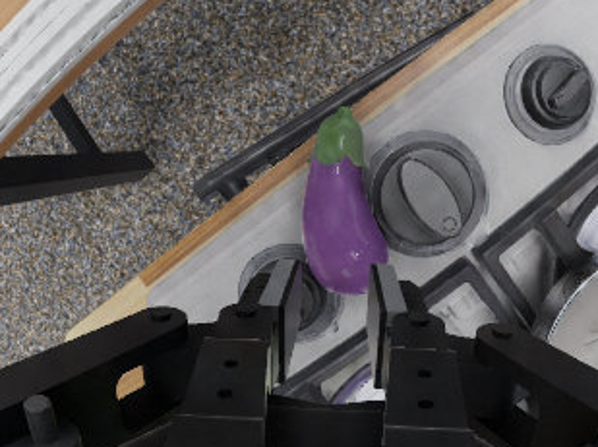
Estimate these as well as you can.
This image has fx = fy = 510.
Q: Report the depth value at the purple eggplant. Reply in plain English.
A: The distance between the lens and the purple eggplant is 20.2 cm.
Q: Before I do anything, I need to know how wide the stove knob at column 442, row 198 is. Reply in plain English.
A: The width of the stove knob at column 442, row 198 is 4.7 cm.
Q: Please tell me the depth of the stove knob at column 442, row 198 as seen from the camera. Reply in plain English.
A: The stove knob at column 442, row 198 is at a depth of 21.4 cm.
